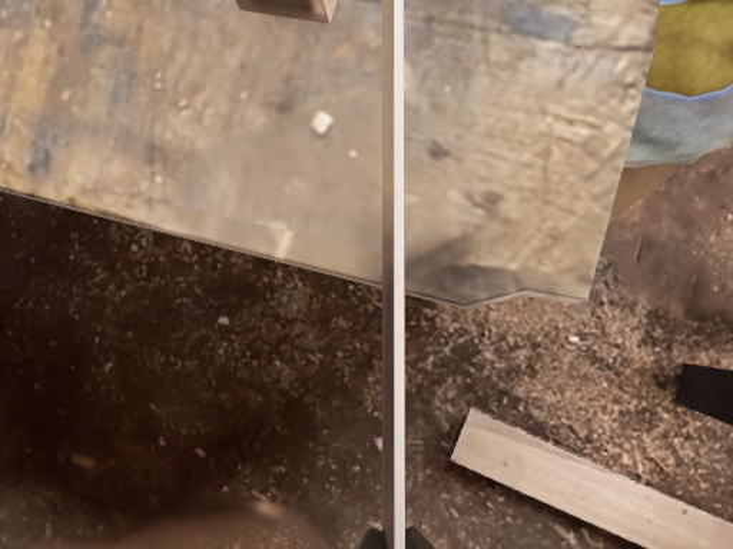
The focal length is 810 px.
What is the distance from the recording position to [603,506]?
1.04 meters

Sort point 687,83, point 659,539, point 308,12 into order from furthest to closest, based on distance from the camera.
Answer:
point 659,539, point 687,83, point 308,12

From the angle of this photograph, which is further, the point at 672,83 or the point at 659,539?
the point at 659,539

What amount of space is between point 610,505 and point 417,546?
1010 millimetres

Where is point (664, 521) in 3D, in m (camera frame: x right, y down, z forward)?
(0.381, 0.315, 1.034)

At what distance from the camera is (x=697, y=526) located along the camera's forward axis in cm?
102.9

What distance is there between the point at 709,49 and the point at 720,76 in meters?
0.04

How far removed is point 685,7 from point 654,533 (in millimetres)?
681

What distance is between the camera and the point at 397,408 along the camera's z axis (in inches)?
3.73

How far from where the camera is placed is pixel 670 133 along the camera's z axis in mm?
798

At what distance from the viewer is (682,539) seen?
103.0 cm

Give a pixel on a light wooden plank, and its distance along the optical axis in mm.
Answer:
(679, 521), 1032 mm

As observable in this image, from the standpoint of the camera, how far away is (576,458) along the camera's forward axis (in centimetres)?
105.3

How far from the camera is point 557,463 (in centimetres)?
105.6

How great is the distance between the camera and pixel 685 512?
3.384 ft

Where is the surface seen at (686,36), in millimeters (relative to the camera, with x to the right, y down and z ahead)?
(264, -196, 668)

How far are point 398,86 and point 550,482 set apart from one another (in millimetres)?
1028

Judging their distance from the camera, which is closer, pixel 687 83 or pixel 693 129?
pixel 687 83
